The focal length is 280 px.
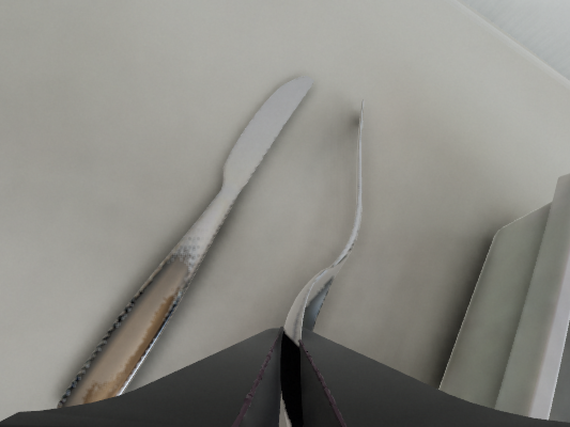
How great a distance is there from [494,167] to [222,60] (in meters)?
0.23

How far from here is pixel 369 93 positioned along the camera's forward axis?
22.5cm

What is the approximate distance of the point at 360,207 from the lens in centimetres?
13.6

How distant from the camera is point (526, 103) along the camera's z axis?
29.7cm

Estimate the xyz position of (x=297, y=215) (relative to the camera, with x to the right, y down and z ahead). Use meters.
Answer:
(0.007, 0.001, 0.164)

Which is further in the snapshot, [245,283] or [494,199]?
[494,199]

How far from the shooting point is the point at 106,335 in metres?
0.11

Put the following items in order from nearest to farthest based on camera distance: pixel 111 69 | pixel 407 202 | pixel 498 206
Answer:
pixel 111 69, pixel 407 202, pixel 498 206

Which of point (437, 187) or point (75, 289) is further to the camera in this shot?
point (437, 187)

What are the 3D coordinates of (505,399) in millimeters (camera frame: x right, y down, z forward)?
(81, 69, 109)

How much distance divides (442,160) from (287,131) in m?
0.13

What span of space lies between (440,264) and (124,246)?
186 mm

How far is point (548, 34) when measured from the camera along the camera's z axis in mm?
336

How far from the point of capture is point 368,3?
0.27 m

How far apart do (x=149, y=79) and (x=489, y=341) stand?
234mm

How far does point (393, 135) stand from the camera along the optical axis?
21.6cm

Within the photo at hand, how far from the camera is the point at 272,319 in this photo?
13.8 centimetres
